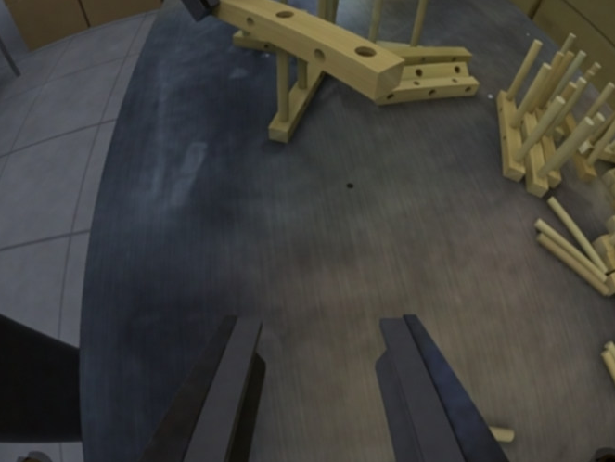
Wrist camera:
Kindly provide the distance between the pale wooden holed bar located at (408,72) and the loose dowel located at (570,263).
Around 25.3 centimeters
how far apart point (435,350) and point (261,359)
Around 5.5 centimeters
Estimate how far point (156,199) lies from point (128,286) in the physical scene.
Around 7.9 centimeters
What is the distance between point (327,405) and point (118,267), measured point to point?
Around 18.9 centimeters
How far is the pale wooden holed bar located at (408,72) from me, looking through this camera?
Around 34.3 centimeters
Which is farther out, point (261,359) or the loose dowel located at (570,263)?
The loose dowel located at (570,263)
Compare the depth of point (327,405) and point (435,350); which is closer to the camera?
Point (435,350)
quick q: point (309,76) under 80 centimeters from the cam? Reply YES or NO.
YES
